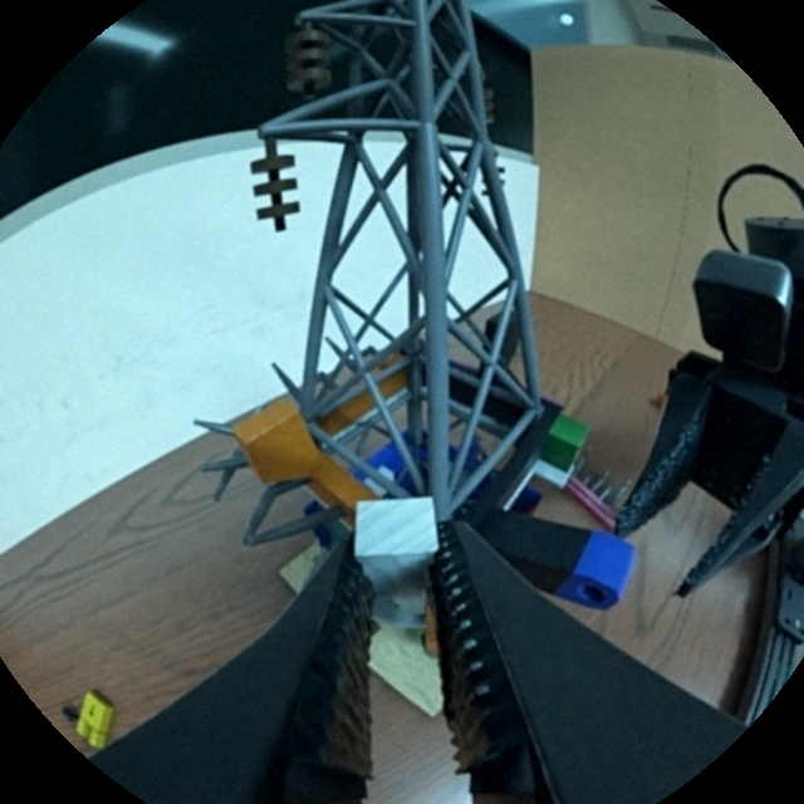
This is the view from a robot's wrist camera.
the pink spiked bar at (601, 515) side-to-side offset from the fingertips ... 22 cm to the right
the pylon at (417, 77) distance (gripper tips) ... 12 cm
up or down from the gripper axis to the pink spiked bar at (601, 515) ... down
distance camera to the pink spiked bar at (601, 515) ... 30 cm
